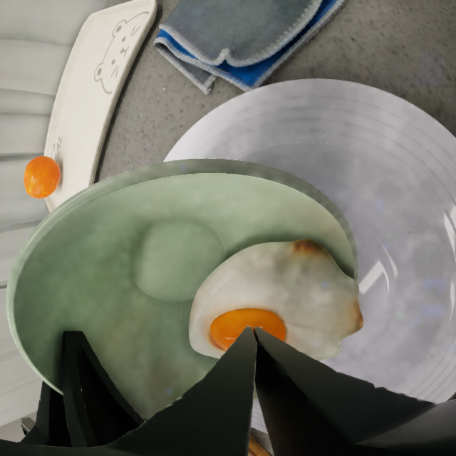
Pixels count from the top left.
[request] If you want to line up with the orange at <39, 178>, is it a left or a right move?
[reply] left
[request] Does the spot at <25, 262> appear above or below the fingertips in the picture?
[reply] above
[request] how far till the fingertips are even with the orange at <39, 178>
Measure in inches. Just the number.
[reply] 8.2
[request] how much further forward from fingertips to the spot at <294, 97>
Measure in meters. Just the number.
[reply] 0.019
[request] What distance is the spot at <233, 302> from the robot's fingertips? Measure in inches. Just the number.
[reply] 1.4
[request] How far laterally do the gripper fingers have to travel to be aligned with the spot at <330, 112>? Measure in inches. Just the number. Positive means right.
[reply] 1.4
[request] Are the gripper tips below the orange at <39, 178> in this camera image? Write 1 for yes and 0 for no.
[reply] 1
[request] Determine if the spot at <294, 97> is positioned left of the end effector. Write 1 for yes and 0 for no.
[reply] 0
